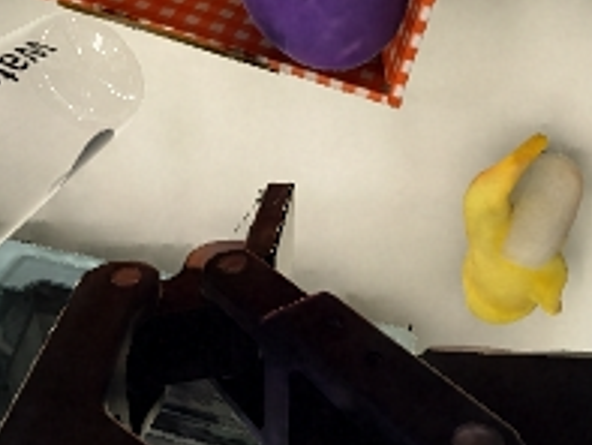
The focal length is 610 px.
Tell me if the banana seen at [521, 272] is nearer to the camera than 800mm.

yes

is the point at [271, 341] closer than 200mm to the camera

yes

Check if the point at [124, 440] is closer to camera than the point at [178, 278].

yes

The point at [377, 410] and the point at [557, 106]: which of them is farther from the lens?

the point at [557, 106]

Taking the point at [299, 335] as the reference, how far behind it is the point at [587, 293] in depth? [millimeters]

about 288mm

